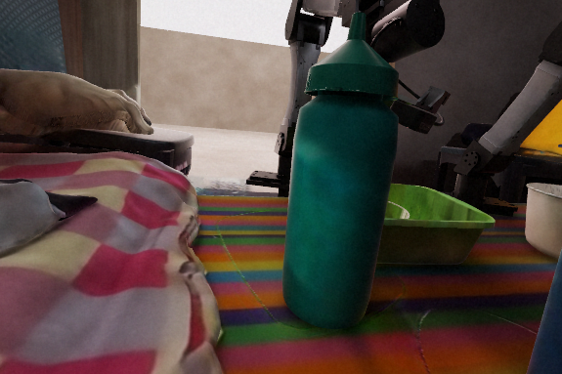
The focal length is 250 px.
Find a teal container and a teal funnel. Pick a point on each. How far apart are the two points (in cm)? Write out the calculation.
Teal container: pixel (323, 179), depth ≈ 21.0 cm
Teal funnel: pixel (365, 66), depth ≈ 19.8 cm
Difference in the image plane ≈ 9.4 cm
Depth difference = 21.0 − 19.8 = 1.2 cm
Total distance = √(difference in the image plane² + depth difference²) = √(9.4² + 1.2²) = 9.5 cm
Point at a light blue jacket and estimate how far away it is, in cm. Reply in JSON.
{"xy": [30, 208], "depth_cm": 23.7}
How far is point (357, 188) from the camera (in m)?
0.206
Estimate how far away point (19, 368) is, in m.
0.144
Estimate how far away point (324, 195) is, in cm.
21.1
